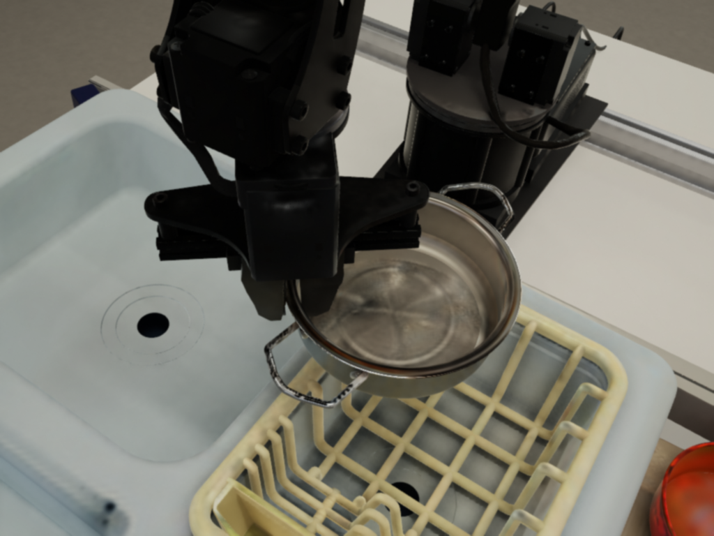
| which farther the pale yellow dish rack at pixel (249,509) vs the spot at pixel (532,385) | the spot at pixel (532,385) |
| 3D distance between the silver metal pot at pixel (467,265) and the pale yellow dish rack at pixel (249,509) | 15 cm |
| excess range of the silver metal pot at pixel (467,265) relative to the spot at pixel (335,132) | 12 cm |
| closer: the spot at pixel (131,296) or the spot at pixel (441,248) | the spot at pixel (441,248) |
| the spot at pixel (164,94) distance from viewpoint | 21 cm |
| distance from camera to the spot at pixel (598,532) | 30 cm |
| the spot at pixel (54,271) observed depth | 45 cm |
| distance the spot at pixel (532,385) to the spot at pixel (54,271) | 29 cm |
